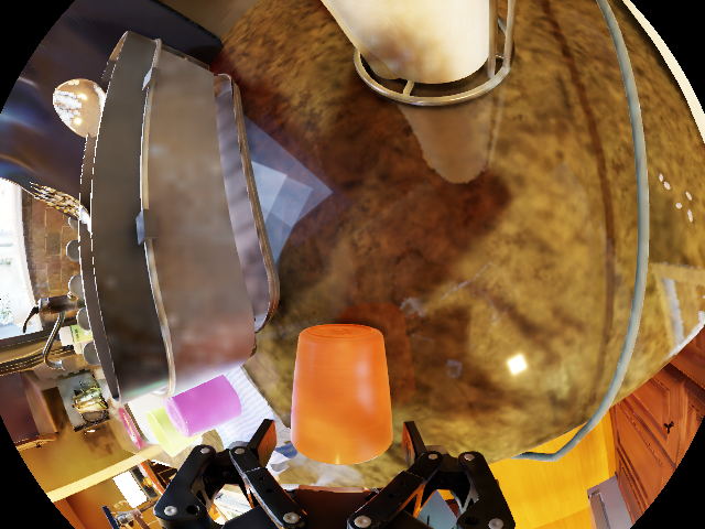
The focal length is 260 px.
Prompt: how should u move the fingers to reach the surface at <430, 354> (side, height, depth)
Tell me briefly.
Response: Go 65 mm right, 49 mm up and 13 mm forward.

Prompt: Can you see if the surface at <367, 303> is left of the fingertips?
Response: no

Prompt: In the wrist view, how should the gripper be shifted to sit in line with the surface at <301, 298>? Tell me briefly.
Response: Shift 35 mm left and 87 mm up.

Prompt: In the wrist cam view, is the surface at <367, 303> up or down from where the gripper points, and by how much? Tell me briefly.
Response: 85 mm up relative to the gripper axis.

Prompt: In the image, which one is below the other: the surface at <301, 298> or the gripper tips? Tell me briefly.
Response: In the image, the gripper tips are below the surface at <301, 298>.

